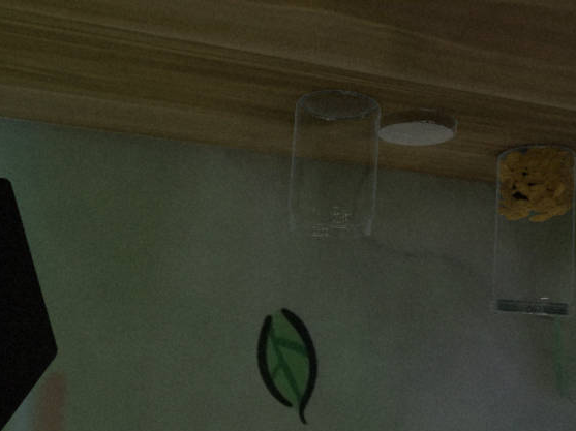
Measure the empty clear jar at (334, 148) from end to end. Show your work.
True span ≈ 12.2 cm
Opposite edges: (329, 236), (338, 90)
Apparent span = √((338 − 329)² + (236 − 90)²) = 146 px
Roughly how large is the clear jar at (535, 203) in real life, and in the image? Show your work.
True span ≈ 14.8 cm
Opposite edges: (532, 302), (538, 145)
Apparent span = √((538 − 532)² + (302 − 145)²) = 157 px
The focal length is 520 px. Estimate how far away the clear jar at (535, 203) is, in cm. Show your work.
Distance from the camera = focal length × true span / apparent span = 520 × 14.8 / 157 = 49.0 cm
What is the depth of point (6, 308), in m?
0.062
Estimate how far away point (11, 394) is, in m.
0.063
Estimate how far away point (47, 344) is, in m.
0.071
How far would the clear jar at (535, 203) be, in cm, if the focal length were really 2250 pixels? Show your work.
Distance from the camera = focal length × true span / apparent span = 2250 × 14.8 / 157 = 212.1 cm
